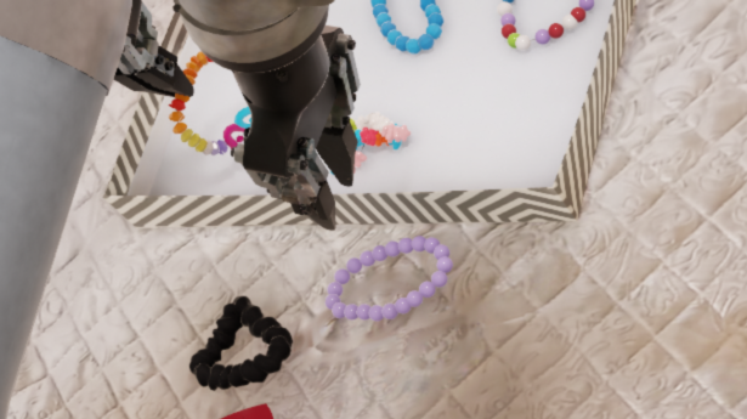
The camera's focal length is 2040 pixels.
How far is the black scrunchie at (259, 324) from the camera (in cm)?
123.9
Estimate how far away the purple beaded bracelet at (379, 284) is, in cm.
125.8
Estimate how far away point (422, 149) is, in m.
1.262
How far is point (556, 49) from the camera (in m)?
1.251
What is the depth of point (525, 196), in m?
1.162
